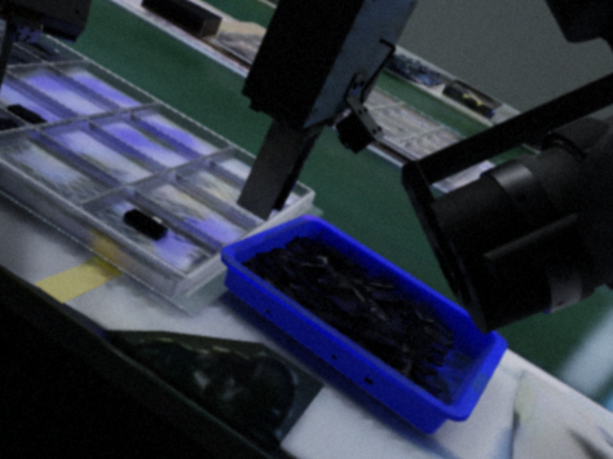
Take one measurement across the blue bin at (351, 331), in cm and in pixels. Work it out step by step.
Real size ≈ 22.0 cm
Edges: (243, 239), (480, 395)
Apparent size = √((480 − 243)² + (395 − 239)²) = 284 px
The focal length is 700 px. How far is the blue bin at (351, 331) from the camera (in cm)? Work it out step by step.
Distance = focal length × real size / apparent size = 700 × 22.0 / 284 = 54.2 cm
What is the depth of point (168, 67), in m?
1.020
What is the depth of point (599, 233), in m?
0.219
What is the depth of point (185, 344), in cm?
46.7
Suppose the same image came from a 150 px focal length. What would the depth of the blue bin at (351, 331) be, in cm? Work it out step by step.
Distance = focal length × real size / apparent size = 150 × 22.0 / 284 = 11.6 cm
